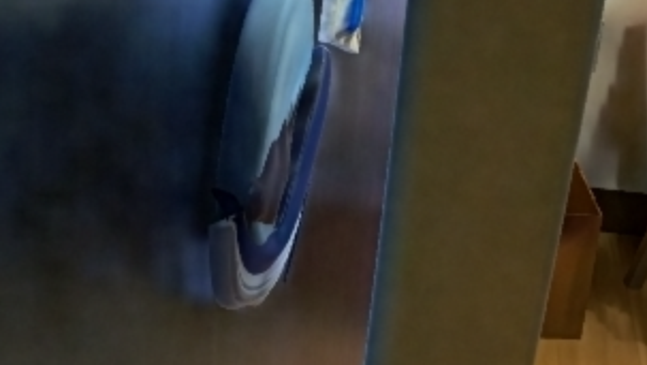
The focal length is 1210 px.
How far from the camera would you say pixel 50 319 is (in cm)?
15.7

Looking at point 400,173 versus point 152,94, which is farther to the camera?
point 152,94

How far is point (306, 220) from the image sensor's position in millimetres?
392

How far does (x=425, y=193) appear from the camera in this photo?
12.1 cm

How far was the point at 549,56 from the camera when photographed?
113mm

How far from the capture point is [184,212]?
22.2 centimetres

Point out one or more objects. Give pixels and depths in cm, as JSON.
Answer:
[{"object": "whale magnet", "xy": [278, 18], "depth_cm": 23.6}, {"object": "colourful rectangular magnet", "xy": [338, 20], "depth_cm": 34.7}]

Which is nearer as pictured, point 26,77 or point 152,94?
point 26,77

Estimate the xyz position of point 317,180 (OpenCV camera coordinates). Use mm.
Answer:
(-2, -1, 407)

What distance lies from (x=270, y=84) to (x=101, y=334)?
69 mm

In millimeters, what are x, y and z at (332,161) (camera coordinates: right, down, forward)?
(3, -8, 443)

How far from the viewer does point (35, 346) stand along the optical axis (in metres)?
0.153

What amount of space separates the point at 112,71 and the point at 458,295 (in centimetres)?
6.7

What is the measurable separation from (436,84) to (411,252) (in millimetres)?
19

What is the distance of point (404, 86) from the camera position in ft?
0.386

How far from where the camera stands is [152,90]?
0.191 m

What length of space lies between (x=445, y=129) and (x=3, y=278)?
0.055 m
